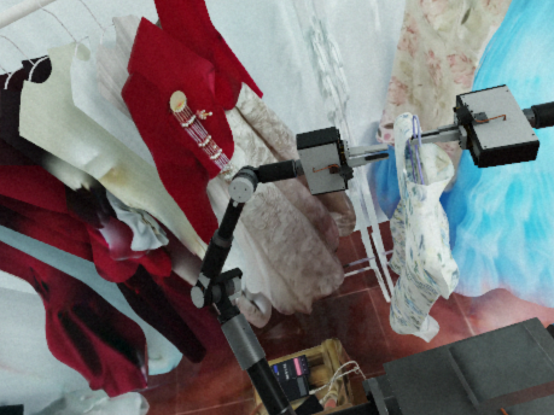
How far would I have to move to get from the beige dress at column 449, row 22 to the red beaded jacket at column 180, row 60 in a straight line? Measure in centimetres. Tell me briefly. Answer: About 65.8 centimeters apart.
What distance separates the beige dress at column 449, row 22 from the camera? Measure in centimetres. Tell me briefly. Answer: Roughly 81.6 centimeters.
What's the distance between the spot at pixel column 220, row 86 and the spot at pixel column 44, row 95? Measure in centimetres. Answer in a sentence. Answer: I'd say 43.8 centimeters.
I'd like the distance from the camera to the red beaded jacket at column 180, row 60. Measure in centimetres. Answer in a sentence. Answer: The red beaded jacket at column 180, row 60 sits about 78.0 centimeters away.
